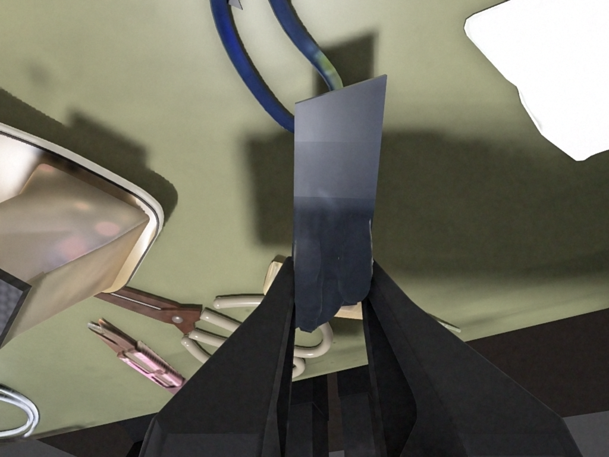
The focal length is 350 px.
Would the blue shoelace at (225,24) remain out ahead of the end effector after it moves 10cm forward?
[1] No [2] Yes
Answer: 1
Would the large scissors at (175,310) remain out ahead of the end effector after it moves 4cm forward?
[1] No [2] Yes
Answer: 2
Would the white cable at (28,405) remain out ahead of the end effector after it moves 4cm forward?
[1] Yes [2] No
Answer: 1
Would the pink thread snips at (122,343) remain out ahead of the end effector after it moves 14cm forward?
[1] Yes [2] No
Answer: 2
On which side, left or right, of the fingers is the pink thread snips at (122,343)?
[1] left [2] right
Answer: 1
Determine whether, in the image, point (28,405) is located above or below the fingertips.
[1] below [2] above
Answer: 1
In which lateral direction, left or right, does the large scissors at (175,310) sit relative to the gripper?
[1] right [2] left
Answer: 2
